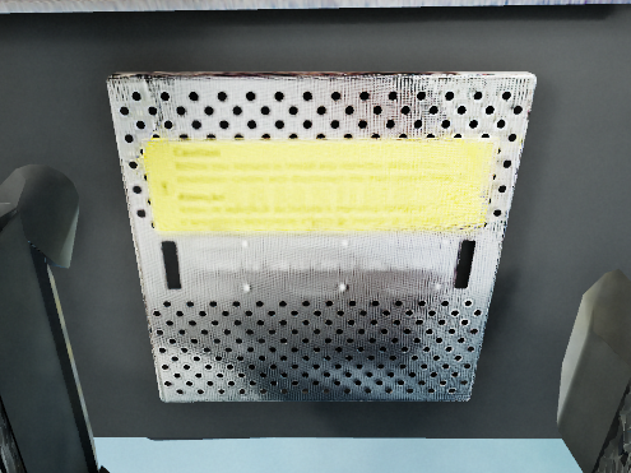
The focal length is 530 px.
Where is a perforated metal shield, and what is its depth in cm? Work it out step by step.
Pixel: (403, 237)
Edge pixels: (132, 236), (504, 236)
Apparent size = 504 - 132 = 372 px
Real size ≈ 7.8 cm
Depth = focal length * real size / apparent size = 530 * 7.8 / 372 = 11.1 cm
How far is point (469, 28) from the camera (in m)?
0.095
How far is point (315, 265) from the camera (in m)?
0.114
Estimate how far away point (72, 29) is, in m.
0.094
